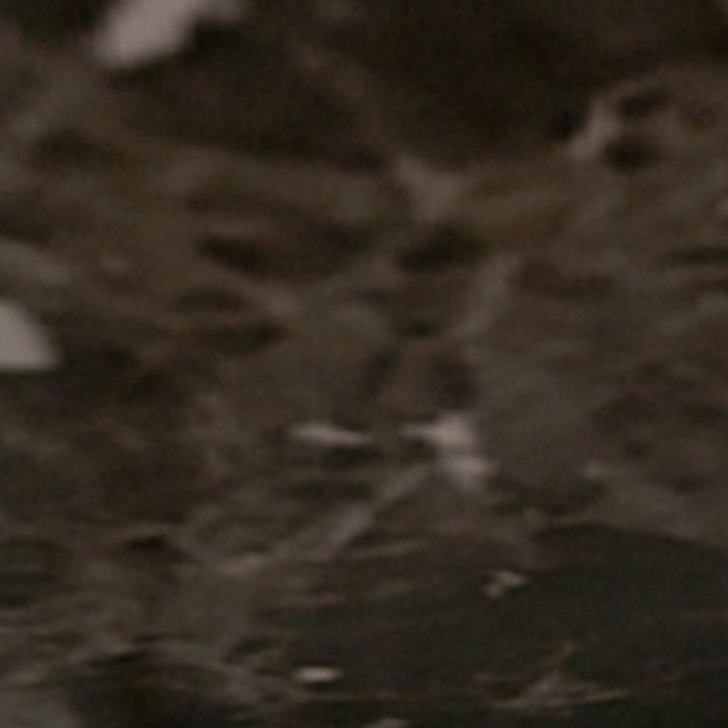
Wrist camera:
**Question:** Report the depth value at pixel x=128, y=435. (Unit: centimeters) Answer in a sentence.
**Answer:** Measured from the camera, pixel x=128, y=435 is 6.8cm away.

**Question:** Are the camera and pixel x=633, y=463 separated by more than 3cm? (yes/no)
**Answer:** yes

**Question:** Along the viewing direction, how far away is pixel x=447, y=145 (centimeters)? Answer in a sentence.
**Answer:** Relative to the camera, pixel x=447, y=145 sits at a depth of 5.4cm.

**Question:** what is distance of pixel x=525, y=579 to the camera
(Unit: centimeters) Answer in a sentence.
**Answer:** The range from the camera to pixel x=525, y=579 is 7.4cm.

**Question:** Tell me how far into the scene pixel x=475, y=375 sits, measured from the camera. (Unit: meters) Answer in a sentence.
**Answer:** The distance between the lens and pixel x=475, y=375 is 0.063m.

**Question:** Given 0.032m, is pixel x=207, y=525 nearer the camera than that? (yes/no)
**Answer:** no

